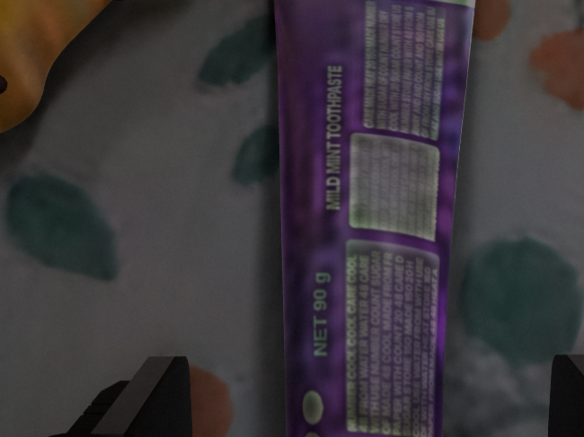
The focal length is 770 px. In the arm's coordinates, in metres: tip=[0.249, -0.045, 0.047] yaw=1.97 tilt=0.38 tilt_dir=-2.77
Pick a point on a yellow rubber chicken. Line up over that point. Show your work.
Yellow rubber chicken: at (10, 54)
Going straight down, the gripper lands at: (367, 396)
Error right in the picture ≈ -0.076 m
Error up in the picture ≈ 0.072 m
Picture right, in the arm's axes = (cos(yaw), sin(yaw)) = (cos(1.97), sin(1.97)) = (-0.389, 0.921)
Picture up, in the arm's axes = (-sin(yaw), cos(yaw)) = (-0.921, -0.389)
Move = error right × picture right + error up × picture up = -0.076 × (-0.389, 0.921) + 0.072 × (-0.921, -0.389) = (-0.037, -0.098) m
New position = tip + move = (0.249, -0.045) + (-0.037, -0.098) = (0.212, -0.143) m
Distance to move = √((-0.037)² + (-0.098)²) = 0.105 m
Lined up to begin with (within 0.02 m)? 0.105 ≥ 0.02, so no
